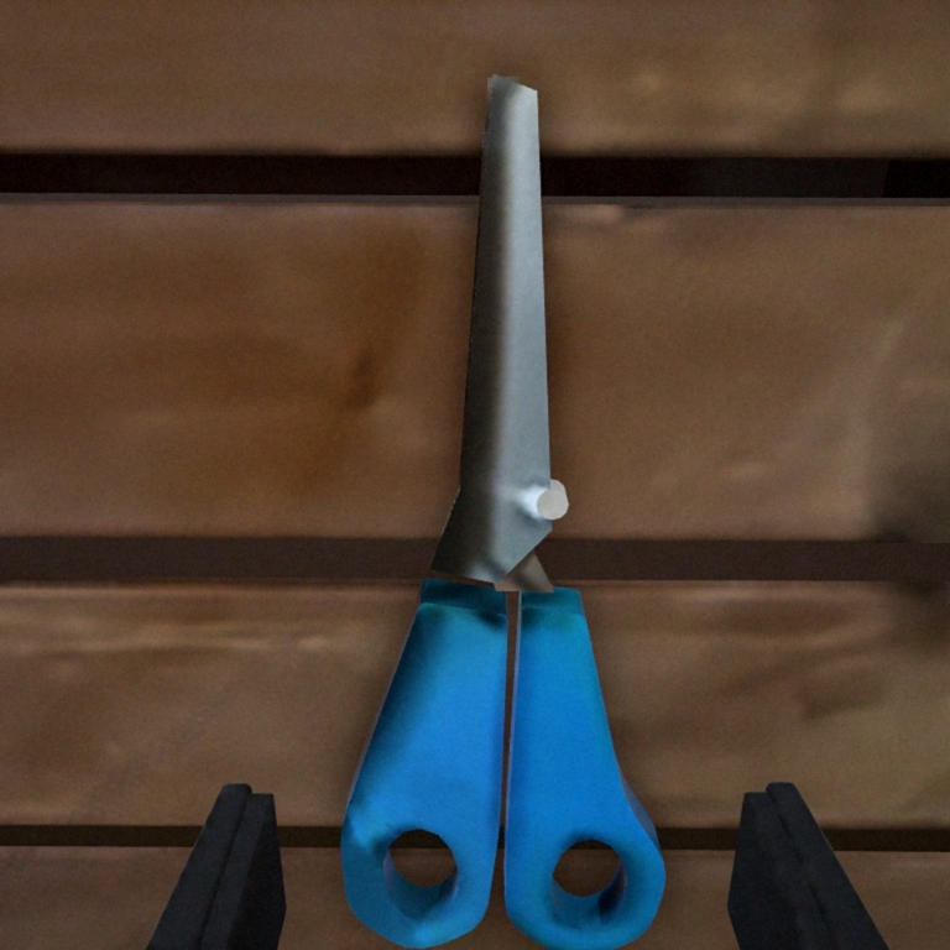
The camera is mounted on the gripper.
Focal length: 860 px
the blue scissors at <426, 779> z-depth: 15.2 centimetres
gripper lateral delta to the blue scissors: Left by 1.3 centimetres
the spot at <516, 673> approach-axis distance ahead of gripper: 3.0 centimetres
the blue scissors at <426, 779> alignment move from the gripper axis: Left by 1.3 centimetres; down by 1.1 centimetres
